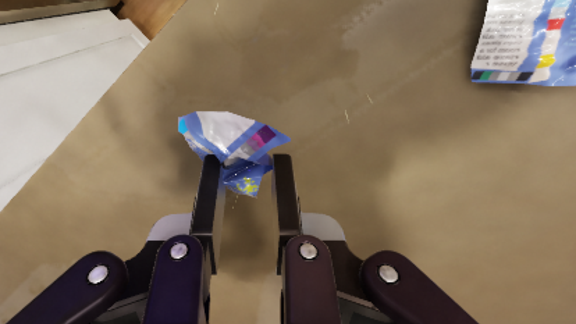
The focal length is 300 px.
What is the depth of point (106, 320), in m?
0.073
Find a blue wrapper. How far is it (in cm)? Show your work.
Location: (235, 134)
Edge pixels: (179, 116), (271, 170)
Apparent span = sqrt((271 - 179)**2 + (170 - 116)**2) = 107 px
Physical span ~ 4.0 cm
Distance from the camera = focal length * physical span / apparent span = 300 * 4.0 / 107 = 11.2 cm
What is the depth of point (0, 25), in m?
0.656
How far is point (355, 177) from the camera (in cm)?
20.8
